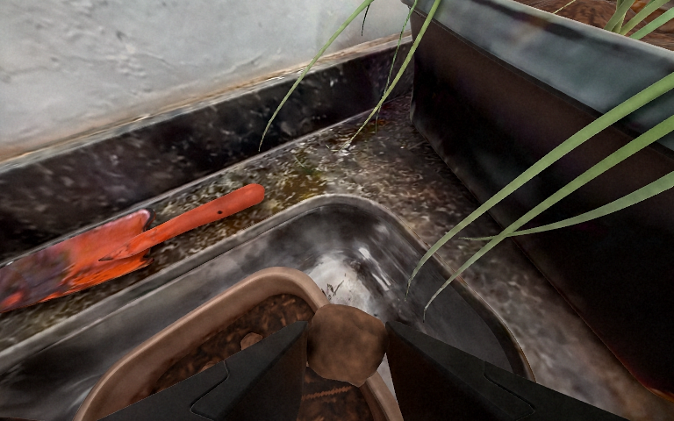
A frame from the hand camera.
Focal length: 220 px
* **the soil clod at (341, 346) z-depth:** 2.5 inches
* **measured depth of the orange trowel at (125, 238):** 9.9 inches
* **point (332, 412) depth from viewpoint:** 7.7 inches
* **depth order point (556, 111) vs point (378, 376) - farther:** point (378, 376)
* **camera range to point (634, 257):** 5.5 inches
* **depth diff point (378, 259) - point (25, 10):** 7.6 inches
